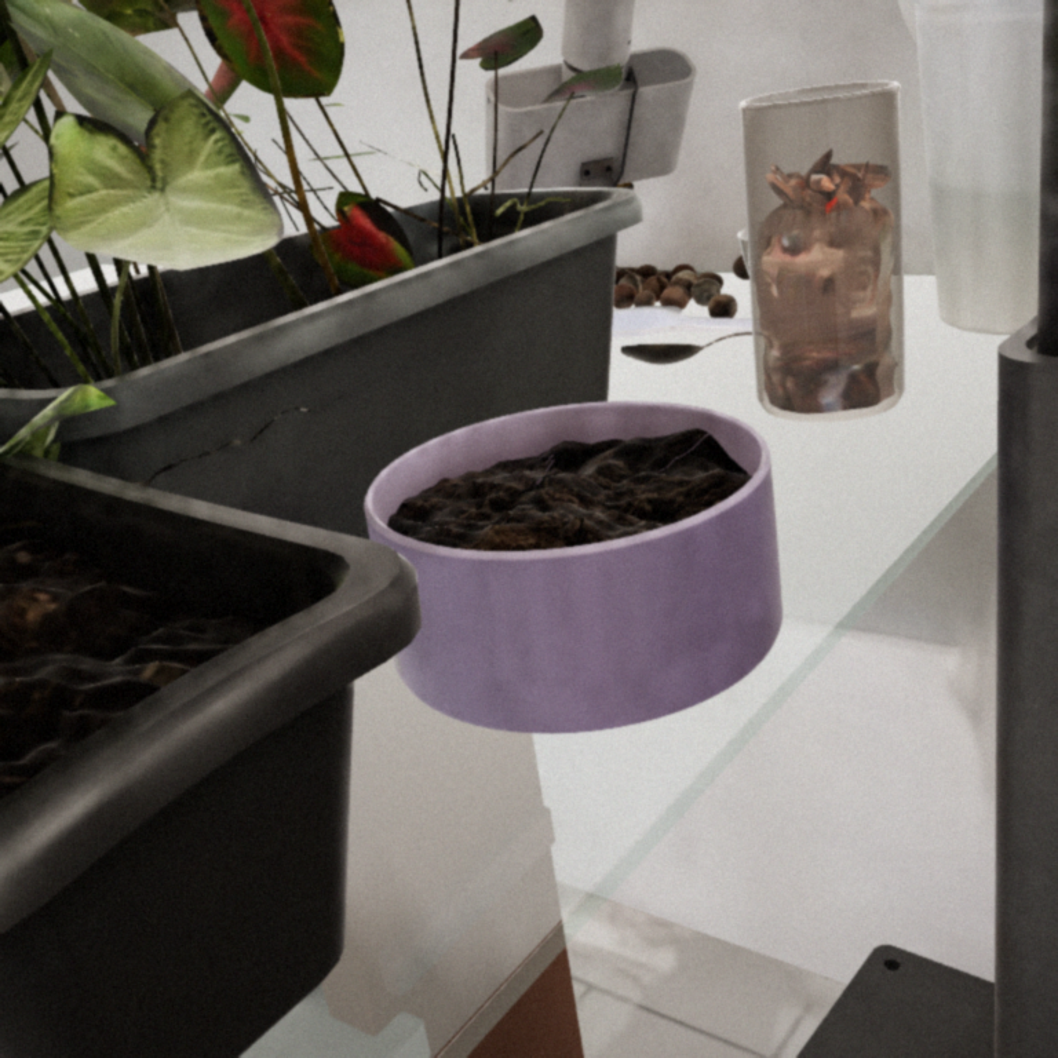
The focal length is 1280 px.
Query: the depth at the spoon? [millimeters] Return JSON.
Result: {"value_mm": 869}
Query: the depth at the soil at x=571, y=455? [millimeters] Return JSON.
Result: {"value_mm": 561}
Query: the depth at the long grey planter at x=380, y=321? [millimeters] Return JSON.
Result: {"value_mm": 567}
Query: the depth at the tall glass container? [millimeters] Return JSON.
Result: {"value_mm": 642}
